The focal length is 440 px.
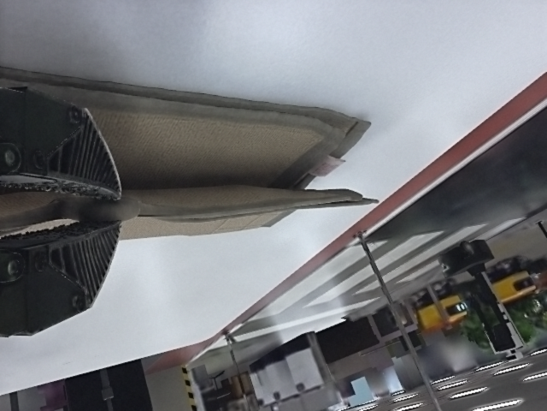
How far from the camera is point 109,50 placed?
0.691ft

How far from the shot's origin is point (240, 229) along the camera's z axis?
433mm

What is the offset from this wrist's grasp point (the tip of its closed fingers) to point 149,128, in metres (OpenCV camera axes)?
(0.003, -0.046, 0.058)

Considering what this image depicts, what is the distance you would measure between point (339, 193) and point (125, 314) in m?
0.41

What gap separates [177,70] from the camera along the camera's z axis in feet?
0.78

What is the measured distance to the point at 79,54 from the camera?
0.21 metres

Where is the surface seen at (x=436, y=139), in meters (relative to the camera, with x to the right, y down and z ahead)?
(0.162, -0.065, 0.439)

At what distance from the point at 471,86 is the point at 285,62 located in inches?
7.41

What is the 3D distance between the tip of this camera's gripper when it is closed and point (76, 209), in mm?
15

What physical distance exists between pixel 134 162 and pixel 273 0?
132mm

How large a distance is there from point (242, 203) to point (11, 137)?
0.16 meters

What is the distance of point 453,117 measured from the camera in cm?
40.7

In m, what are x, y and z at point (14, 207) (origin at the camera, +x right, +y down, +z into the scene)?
(-0.131, 0.001, 0.223)

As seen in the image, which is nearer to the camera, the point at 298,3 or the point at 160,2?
the point at 160,2

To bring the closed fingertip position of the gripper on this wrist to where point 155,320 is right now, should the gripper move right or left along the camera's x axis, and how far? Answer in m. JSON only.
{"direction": "left", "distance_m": 0.112}

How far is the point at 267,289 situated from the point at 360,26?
57.9 centimetres

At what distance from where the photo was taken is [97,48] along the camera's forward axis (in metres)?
0.21

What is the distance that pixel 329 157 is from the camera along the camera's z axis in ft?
1.22

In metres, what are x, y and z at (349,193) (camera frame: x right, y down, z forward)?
(0.057, -0.009, 0.333)

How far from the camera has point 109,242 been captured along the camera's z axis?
0.18 metres

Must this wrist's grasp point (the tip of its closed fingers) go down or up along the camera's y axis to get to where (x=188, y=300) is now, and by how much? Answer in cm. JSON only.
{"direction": "down", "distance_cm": 14.2}

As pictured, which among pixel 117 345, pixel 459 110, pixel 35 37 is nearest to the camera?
pixel 35 37

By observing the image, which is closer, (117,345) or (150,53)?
(150,53)

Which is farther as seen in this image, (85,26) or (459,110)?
(459,110)

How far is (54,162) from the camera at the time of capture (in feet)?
0.46

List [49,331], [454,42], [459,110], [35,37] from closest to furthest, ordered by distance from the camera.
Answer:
[35,37]
[454,42]
[459,110]
[49,331]

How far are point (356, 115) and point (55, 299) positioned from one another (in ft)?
0.87
